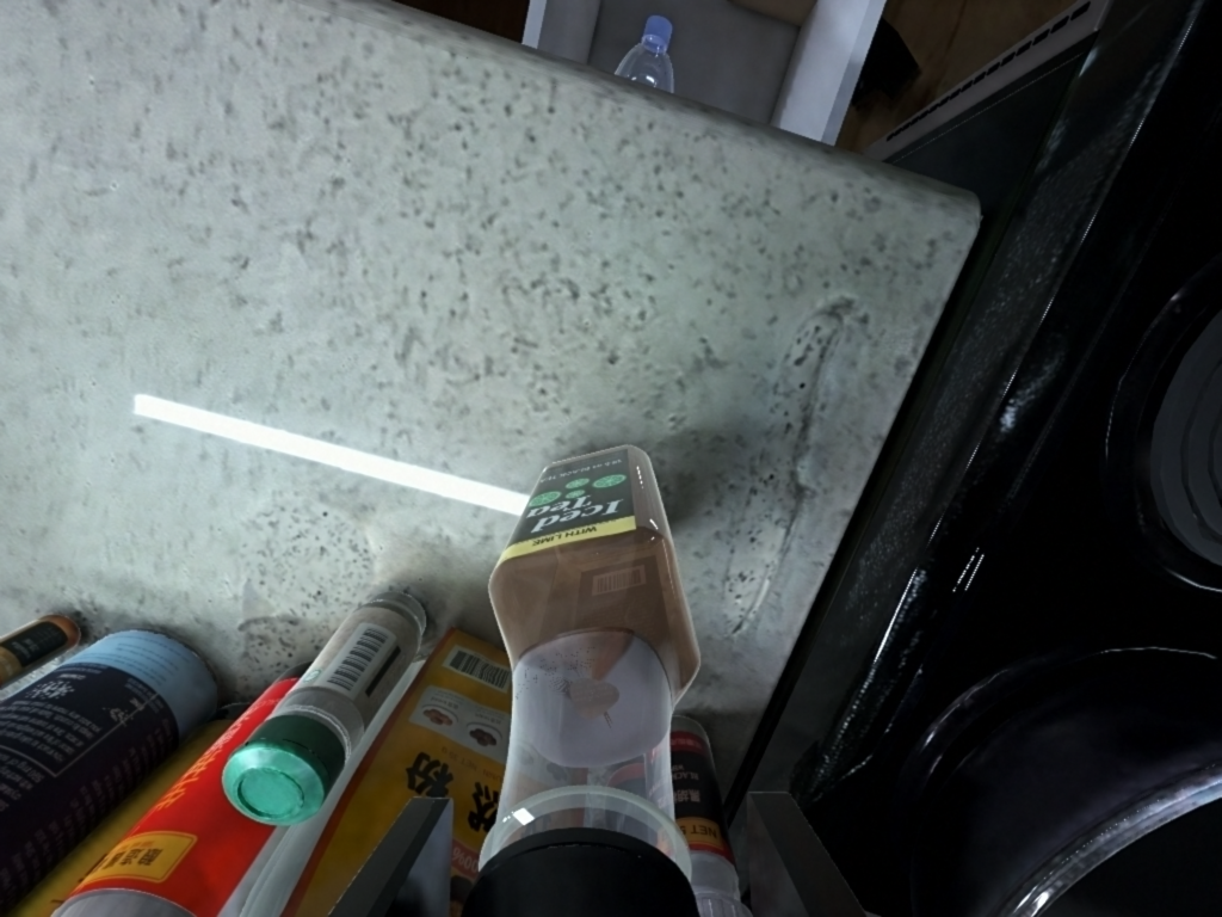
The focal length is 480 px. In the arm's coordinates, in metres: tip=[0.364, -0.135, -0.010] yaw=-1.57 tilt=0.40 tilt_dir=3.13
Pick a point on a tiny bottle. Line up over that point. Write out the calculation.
Tiny bottle: pixel (55, 640)
Going straight down, the gripper lands at: (605, 682)
Error right in the image ≈ -0.331 m
Error up in the image ≈ -0.087 m (as if seen from straight overhead; perspective puts the point's pixel above the landing spot)
Image right, in the arm's axes = (cos(yaw), sin(yaw)) = (cos(-1.57), sin(-1.57)) = (0.001, -1.000)
Image up, in the arm's axes = (-sin(yaw), cos(yaw)) = (1.000, 0.001)
Move = error right × image right + error up × image up = -0.331 × (0.001, -1.000) + (-0.087) × (1.000, 0.001) = (-0.087, 0.331) m
New position = tip + move = (0.364, -0.135) + (-0.087, 0.331) = (0.277, 0.196) m
Distance to move = √((-0.087)² + 0.331²) = 0.342 m
Lined up before moving (within 0.02 m)? 0.342 ≥ 0.02, so no
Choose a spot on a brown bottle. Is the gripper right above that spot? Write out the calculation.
Brown bottle: pixel (588, 644)
Going straight down, the gripper lands at: (605, 682)
Error right in the image ≈ -0.004 m
Error up in the image ≈ 0.017 m
Image right, in the arm's axes = (cos(yaw), sin(yaw)) = (cos(-1.57), sin(-1.57)) = (0.001, -1.000)
Image up, in the arm's axes = (-sin(yaw), cos(yaw)) = (1.000, 0.001)
Move = error right × image right + error up × image up = -0.004 × (0.001, -1.000) + 0.017 × (1.000, 0.001) = (0.017, 0.004) m
New position = tip + move = (0.364, -0.135) + (0.017, 0.004) = (0.381, -0.131) m
Distance to move = √(0.017² + 0.004²) = 0.017 m
Lined up (within 0.02 m)? 0.017 < 0.02, so yes
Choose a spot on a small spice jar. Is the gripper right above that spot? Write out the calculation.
Small spice jar: pixel (364, 638)
Going straight down, the gripper lands at: (605, 682)
Error right in the image ≈ -0.125 m
Error up in the image ≈ -0.060 m (as if seen from straight overhead; perspective puts the point's pixel above the landing spot)
Image right, in the arm's axes = (cos(yaw), sin(yaw)) = (cos(-1.57), sin(-1.57)) = (0.001, -1.000)
Image up, in the arm's axes = (-sin(yaw), cos(yaw)) = (1.000, 0.001)
Move = error right × image right + error up × image up = -0.125 × (0.001, -1.000) + (-0.060) × (1.000, 0.001) = (-0.060, 0.125) m
New position = tip + move = (0.364, -0.135) + (-0.060, 0.125) = (0.304, -0.010) m
Distance to move = √((-0.060)² + 0.125²) = 0.139 m
Lined up (within 0.02 m)? 0.139 ≥ 0.02, so no
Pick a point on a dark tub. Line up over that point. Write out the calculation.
Dark tub: pixel (49, 725)
Going straight down, the gripper lands at: (605, 682)
Error right in the image ≈ -0.275 m
Error up in the image ≈ -0.095 m
Image right, in the arm's axes = (cos(yaw), sin(yaw)) = (cos(-1.57), sin(-1.57)) = (0.001, -1.000)
Image up, in the arm's axes = (-sin(yaw), cos(yaw)) = (1.000, 0.001)
Move = error right × image right + error up × image up = -0.275 × (0.001, -1.000) + (-0.095) × (1.000, 0.001) = (-0.095, 0.275) m
New position = tip + move = (0.364, -0.135) + (-0.095, 0.275) = (0.269, 0.140) m
Distance to move = √((-0.095)² + 0.275²) = 0.291 m
Lined up before moving (within 0.02 m)? 0.291 ≥ 0.02, so no
